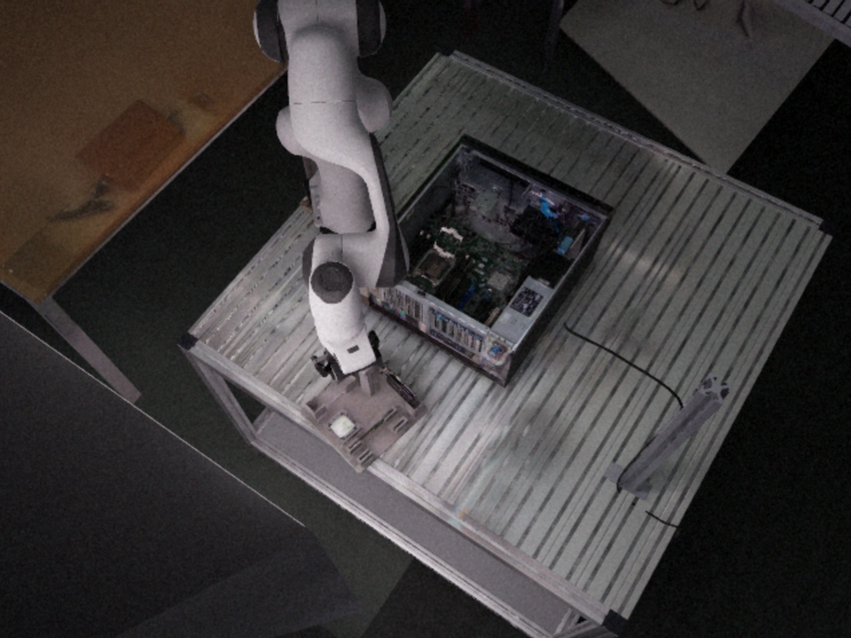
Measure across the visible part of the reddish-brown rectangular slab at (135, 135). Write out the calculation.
Physical size: about 25.9 cm
Endpoints: (97, 170), (160, 113)
Apparent size = sqrt((160 - 97)^2 + (170 - 113)^2) = 85 px
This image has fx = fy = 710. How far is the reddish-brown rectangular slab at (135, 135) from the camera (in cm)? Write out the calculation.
Distance from the camera = focal length * physical size / apparent size = 710 * 25.9 / 85 = 216.3 cm
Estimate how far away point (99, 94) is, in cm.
216.0
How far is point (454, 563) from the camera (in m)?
2.160
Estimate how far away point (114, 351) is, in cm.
265.7
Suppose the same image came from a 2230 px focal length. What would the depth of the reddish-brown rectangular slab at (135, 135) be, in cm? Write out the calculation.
Distance from the camera = focal length * physical size / apparent size = 2230 * 25.9 / 85 = 679.5 cm
